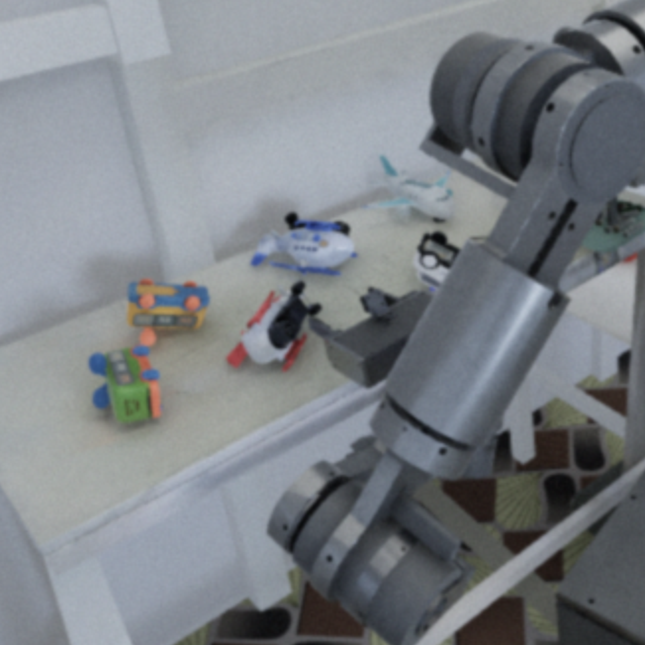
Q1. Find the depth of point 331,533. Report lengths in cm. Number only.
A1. 68.9

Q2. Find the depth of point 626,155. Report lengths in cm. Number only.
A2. 63.4

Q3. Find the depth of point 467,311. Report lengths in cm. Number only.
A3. 62.9

